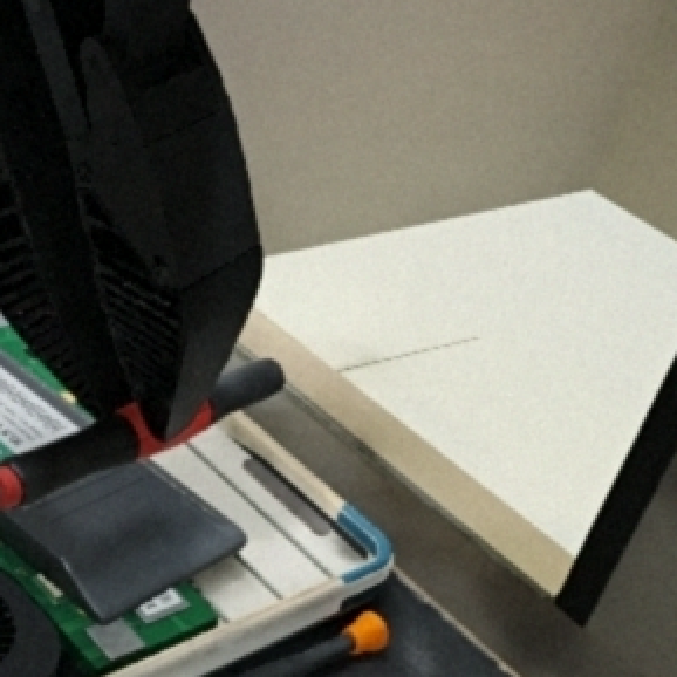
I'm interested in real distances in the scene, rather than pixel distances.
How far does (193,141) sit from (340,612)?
0.808 feet

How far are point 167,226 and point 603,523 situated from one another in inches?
58.22

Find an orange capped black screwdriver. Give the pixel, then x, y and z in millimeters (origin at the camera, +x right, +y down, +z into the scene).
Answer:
(357, 640), at (7, 109, 439)

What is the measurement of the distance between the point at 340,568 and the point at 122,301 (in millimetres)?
228

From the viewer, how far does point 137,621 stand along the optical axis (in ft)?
1.313

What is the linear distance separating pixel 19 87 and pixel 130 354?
0.202 feet

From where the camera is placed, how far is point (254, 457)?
0.517m

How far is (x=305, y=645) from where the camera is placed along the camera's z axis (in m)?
0.444

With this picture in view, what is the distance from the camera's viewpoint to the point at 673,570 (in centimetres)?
159.3

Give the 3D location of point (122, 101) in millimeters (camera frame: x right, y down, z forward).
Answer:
(-41, -45, 243)

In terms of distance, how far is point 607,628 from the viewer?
1.684 meters

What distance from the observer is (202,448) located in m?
0.515

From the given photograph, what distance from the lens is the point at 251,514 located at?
486mm

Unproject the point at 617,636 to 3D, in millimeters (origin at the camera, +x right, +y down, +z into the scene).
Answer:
(382, 406, 1675)

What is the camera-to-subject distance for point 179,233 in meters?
0.254
